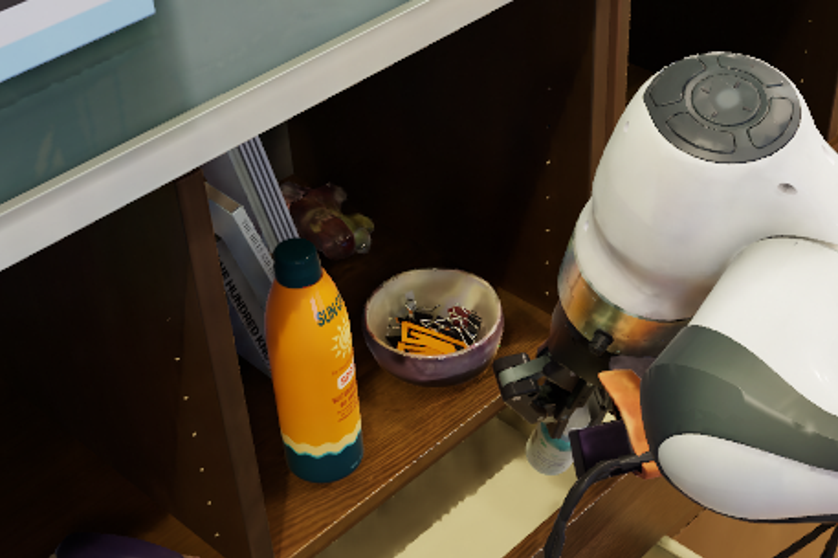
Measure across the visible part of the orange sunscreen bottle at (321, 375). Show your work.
True size: about 5.7 cm
Edges: (273, 383), (355, 371)
Size in pixels = sqrt((355 - 273)^2 + (383 - 371)^2) = 83 px
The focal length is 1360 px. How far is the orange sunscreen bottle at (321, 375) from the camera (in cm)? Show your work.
Depth = focal length * true size / size in pixels = 1360 * 5.7 / 83 = 93.4 cm
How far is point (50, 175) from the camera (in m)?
0.636
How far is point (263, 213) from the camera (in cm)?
102.2
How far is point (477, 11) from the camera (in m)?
0.806
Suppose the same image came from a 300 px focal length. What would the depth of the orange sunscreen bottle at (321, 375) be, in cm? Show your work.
Depth = focal length * true size / size in pixels = 300 * 5.7 / 83 = 20.6 cm
